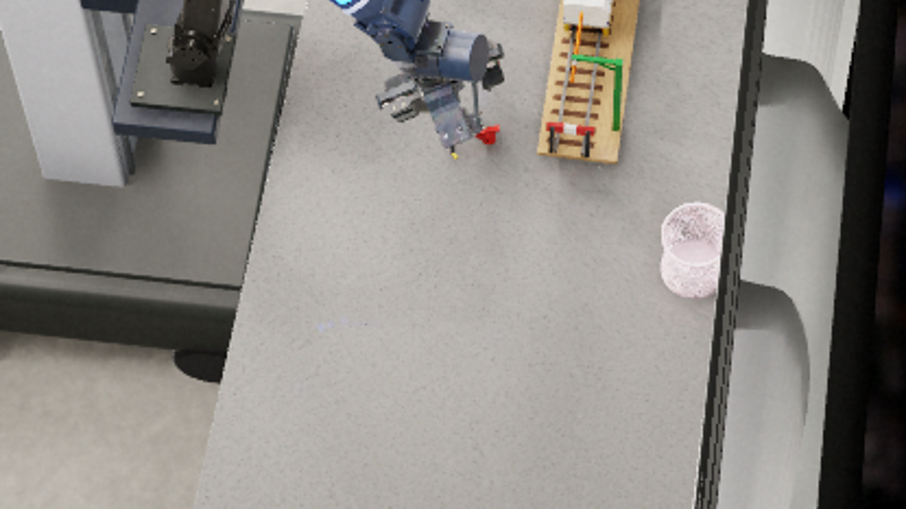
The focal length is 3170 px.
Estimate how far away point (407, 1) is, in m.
3.823
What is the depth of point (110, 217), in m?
4.757
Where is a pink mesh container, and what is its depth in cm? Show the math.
Location: (690, 267)
Opposite edges: (686, 297), (694, 203)
Apparent size = √((694 - 686)² + (297 - 203)²) = 94 px
Actual size ≈ 12.5 cm
Depth = focal length · actual size / apparent size = 3170 · 12.5 / 94 = 421.5 cm
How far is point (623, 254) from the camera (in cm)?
412.9
